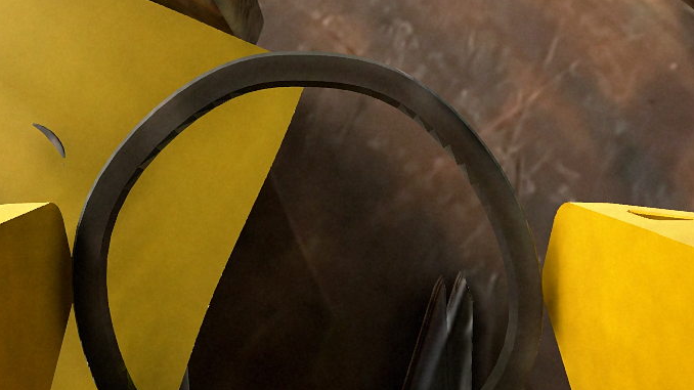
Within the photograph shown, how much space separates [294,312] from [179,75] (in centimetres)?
12.7

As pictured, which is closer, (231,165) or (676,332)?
(676,332)

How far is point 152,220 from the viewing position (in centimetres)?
13.2

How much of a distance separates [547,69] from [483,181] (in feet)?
0.66

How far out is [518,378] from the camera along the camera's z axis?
0.263 ft

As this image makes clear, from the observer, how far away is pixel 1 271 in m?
0.06

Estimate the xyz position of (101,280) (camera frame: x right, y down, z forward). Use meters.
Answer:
(-0.032, 0.011, 0.074)

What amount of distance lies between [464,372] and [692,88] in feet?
0.51

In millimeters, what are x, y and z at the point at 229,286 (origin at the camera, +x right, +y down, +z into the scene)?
(-48, 37, 237)

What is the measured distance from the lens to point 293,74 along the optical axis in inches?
2.91

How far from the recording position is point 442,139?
7.7cm

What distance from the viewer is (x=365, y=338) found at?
9.53 inches

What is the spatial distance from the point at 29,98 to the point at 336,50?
0.14m

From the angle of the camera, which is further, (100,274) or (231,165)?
(231,165)

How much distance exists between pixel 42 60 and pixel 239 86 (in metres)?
0.08

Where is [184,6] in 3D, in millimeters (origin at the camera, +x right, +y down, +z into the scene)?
(-46, -53, 161)

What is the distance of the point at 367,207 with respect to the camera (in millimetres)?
246

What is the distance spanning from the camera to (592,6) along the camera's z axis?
0.863 feet

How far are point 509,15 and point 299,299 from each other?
0.492ft

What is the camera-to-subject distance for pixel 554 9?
0.26m
